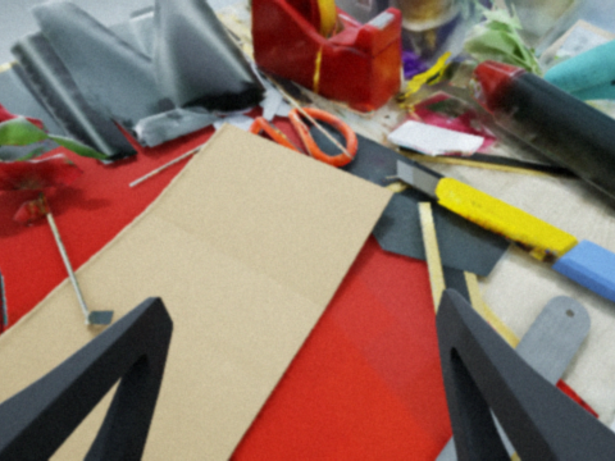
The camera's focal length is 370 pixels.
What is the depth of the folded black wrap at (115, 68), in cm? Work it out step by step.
Actual size ≈ 20.9 cm
Endpoints: (39, 97), (224, 27)
Size in the image = √((224 - 39)² + (97 - 27)²) = 198 px
Depth = focal length × actual size / size in the image = 370 × 20.9 / 198 = 39.1 cm
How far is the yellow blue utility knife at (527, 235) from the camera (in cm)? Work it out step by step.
Actual size ≈ 2.6 cm
Endpoints: (521, 249), (537, 217)
Size in the image = √((537 - 521)² + (249 - 217)²) = 36 px
Depth = focal length × actual size / size in the image = 370 × 2.6 / 36 = 26.7 cm
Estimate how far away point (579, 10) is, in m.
0.371
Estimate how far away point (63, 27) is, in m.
0.422
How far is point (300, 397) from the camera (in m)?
0.212
